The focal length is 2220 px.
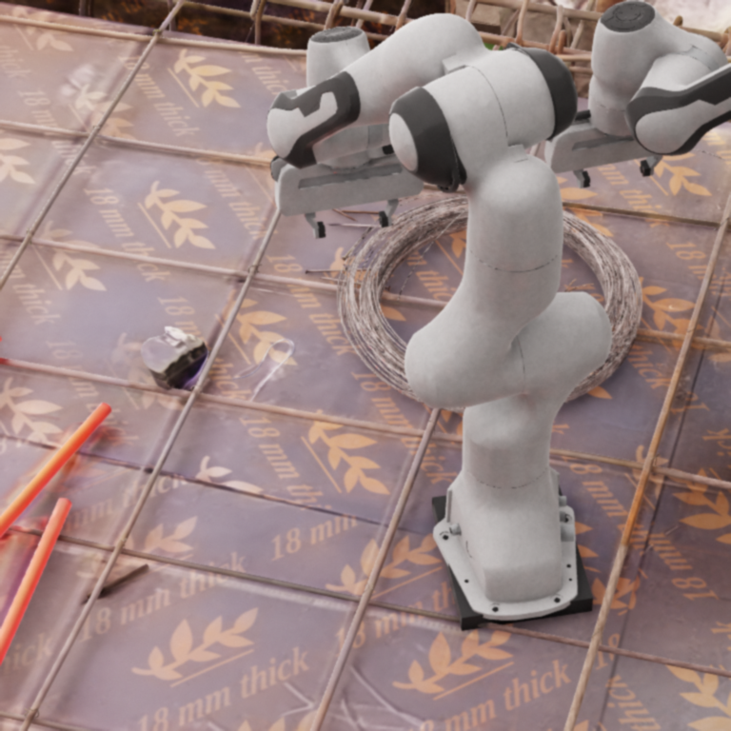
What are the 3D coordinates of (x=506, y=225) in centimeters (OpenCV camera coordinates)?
(15.6, -15.5, 244.5)

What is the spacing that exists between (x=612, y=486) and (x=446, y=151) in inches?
28.85

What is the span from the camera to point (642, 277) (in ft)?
10.710

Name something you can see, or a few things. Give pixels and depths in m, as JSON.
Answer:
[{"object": "orange-red pipe", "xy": [47, 541], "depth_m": 2.904}, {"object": "grey stone chunk", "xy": [173, 358], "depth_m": 3.105}, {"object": "wire coil", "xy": [373, 316], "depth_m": 3.162}]

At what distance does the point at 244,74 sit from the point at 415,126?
1246mm

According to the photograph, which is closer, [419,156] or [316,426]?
[419,156]

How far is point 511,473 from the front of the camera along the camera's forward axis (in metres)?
2.754

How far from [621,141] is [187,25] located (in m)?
1.191

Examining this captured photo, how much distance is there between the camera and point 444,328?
8.548ft

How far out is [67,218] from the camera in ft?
11.123

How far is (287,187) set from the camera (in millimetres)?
2961

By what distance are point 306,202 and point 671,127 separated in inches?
19.83

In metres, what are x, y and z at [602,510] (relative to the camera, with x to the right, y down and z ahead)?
(0.317, 0.194, 2.958)

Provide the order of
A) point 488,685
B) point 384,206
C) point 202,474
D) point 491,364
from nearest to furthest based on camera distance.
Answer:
point 491,364 → point 488,685 → point 202,474 → point 384,206

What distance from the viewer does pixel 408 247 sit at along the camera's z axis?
3.254 meters

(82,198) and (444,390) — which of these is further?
(82,198)

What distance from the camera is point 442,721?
2729 mm

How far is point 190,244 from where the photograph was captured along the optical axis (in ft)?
10.956
